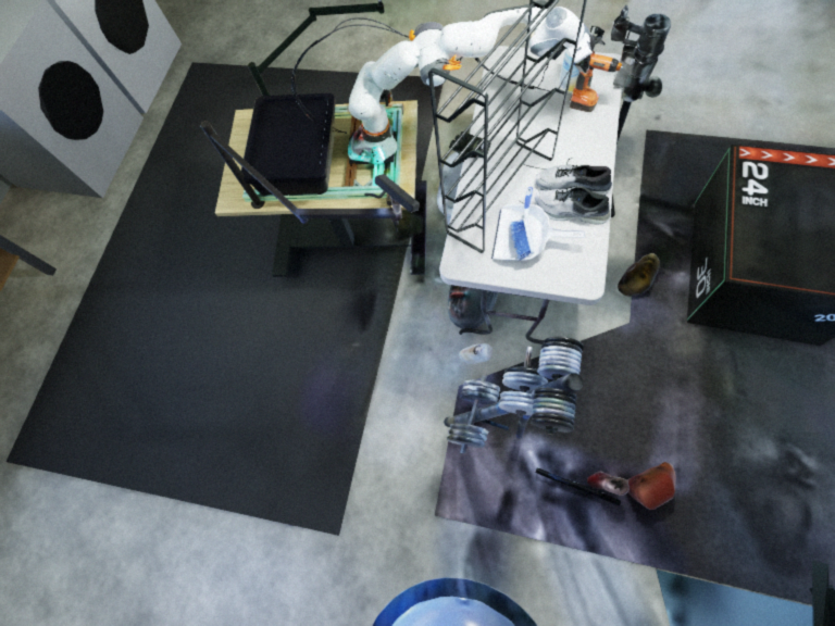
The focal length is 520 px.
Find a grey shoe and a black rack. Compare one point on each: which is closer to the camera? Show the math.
Grey shoe: at (594, 213), depth: about 195.5 cm
Black rack: at (474, 99), depth: about 130.9 cm
Comparison: 130.9 < 195.5
Answer: black rack
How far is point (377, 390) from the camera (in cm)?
274.2
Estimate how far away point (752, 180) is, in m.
2.409
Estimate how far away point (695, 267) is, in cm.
270.8
